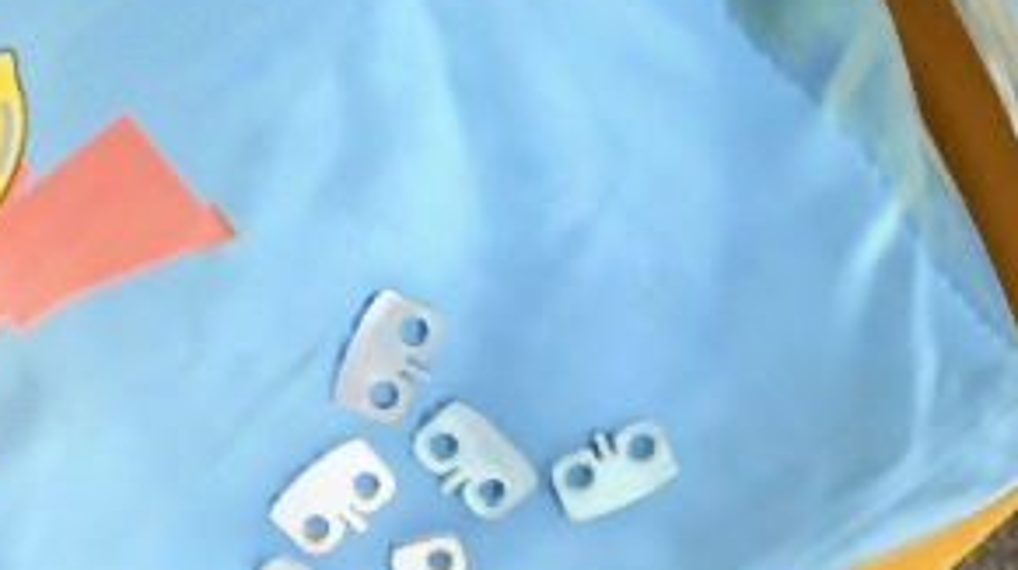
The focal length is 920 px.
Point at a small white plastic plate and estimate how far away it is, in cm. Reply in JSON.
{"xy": [613, 487], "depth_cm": 13.4}
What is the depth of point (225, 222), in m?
0.127
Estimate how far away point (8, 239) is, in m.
0.128
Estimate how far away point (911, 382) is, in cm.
12.8
